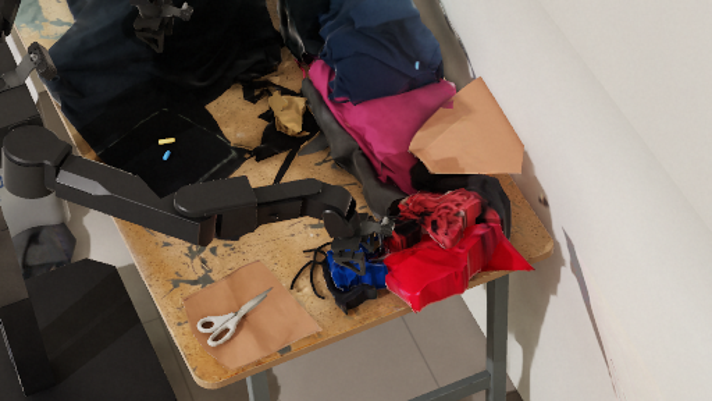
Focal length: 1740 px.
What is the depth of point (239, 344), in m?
3.76
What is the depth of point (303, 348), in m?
3.75
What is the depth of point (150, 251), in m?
3.96
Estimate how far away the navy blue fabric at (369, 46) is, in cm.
433.5
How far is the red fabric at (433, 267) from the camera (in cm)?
385.5
